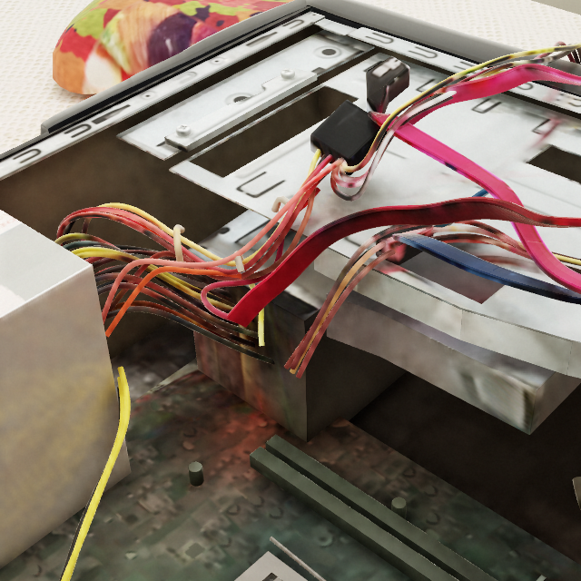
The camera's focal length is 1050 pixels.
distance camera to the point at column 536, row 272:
14.3in
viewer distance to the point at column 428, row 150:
14.6in
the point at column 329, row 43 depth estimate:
20.1in
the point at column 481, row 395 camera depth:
14.6in
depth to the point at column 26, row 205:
17.1in
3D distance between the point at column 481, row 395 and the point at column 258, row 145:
8.4in
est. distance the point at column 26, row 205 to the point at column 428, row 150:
6.7in
